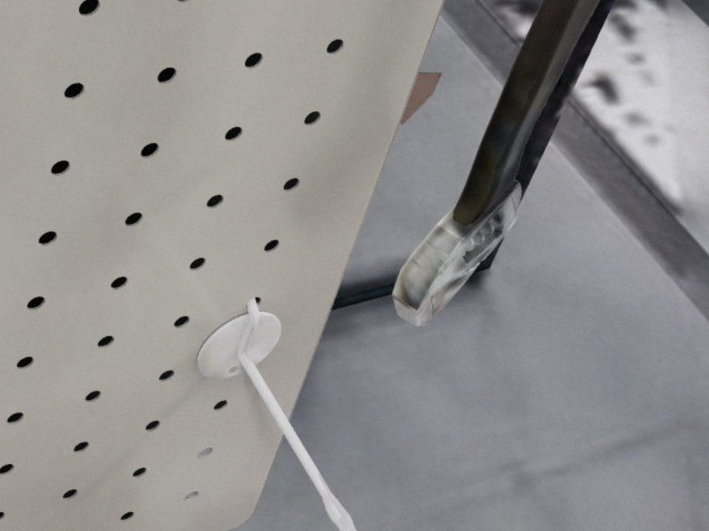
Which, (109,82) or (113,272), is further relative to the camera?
(113,272)

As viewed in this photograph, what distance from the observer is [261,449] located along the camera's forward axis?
64.0 cm

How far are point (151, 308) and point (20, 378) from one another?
49 millimetres

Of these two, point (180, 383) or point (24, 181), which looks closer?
point (24, 181)

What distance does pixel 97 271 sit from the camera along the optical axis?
49.8 centimetres

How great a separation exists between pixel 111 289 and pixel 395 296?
117 millimetres

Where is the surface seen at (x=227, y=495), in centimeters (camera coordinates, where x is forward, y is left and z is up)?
(65.4, 5.3, -9.6)

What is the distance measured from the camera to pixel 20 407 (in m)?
0.529

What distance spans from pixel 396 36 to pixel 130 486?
218 mm

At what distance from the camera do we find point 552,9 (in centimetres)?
37.3

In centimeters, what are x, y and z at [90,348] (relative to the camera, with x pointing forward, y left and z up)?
(52.6, 8.8, -2.8)

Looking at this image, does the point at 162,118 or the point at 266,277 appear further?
the point at 266,277

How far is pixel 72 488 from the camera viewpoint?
584 mm

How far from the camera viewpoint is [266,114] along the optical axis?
48.6 cm

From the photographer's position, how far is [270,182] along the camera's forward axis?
51.2cm

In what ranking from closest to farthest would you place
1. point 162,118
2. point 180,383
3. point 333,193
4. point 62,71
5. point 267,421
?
point 62,71
point 162,118
point 333,193
point 180,383
point 267,421

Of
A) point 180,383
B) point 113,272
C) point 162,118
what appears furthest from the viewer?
point 180,383

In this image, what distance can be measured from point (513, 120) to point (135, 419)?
9.10 inches

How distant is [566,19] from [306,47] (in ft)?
0.389

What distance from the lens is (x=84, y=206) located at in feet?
1.546

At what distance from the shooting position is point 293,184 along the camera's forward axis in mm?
640

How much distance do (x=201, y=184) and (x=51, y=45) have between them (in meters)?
0.089

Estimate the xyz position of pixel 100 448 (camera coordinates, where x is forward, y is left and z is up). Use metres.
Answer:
(0.574, 0.093, -0.067)
